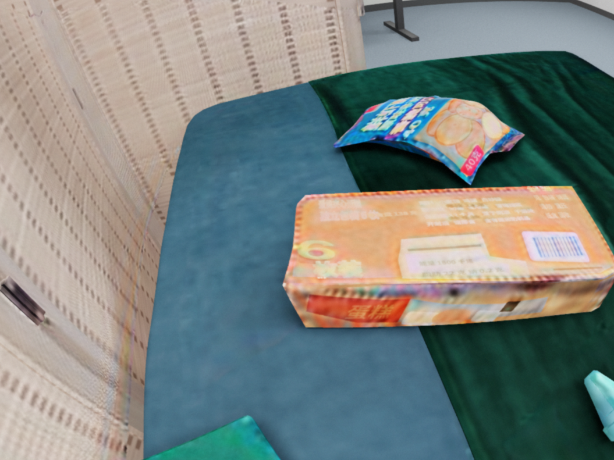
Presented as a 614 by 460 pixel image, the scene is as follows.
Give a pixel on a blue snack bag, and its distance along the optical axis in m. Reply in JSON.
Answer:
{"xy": [471, 139], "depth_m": 0.335}

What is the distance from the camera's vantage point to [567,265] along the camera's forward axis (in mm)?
199

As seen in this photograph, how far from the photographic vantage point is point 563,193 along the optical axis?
242 mm

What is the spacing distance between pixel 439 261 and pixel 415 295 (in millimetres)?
25

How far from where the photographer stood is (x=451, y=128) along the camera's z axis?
34.2cm

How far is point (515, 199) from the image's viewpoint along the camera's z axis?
247mm

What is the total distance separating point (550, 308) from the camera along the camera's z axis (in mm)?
215

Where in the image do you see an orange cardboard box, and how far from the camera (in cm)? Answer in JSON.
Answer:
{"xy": [383, 270], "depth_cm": 22.5}

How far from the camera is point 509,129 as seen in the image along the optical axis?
0.360m

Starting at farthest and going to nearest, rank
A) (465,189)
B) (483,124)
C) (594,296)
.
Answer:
1. (483,124)
2. (465,189)
3. (594,296)

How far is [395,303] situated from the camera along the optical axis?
23.1cm

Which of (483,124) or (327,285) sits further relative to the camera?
(483,124)

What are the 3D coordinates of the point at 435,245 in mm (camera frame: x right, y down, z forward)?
(82, 10, 232)

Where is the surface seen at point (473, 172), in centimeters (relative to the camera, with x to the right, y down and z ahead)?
(15.5, -5.4, 32.8)

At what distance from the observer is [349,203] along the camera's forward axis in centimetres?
27.2

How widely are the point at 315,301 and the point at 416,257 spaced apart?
6.9cm

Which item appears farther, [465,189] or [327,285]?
[465,189]

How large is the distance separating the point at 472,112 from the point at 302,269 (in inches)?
9.61

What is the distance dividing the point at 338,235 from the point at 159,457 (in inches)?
7.11
